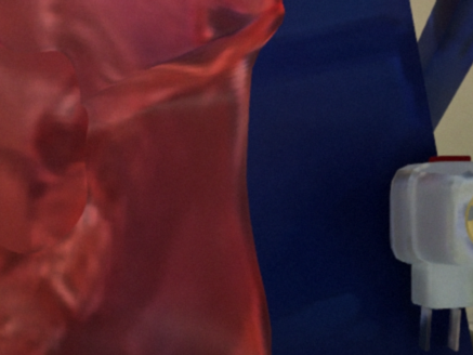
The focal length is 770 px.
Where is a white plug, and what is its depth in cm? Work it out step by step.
Location: (437, 211)
Opposite edges: (460, 156), (460, 316)
Span in the image = 316 − 156 = 160 px
True span ≈ 6.4 cm
Depth = focal length × true span ÷ span in the image = 770 × 6.4 ÷ 160 = 30.8 cm
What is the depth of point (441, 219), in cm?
28.2
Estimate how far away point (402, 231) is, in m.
0.305
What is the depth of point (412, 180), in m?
0.300
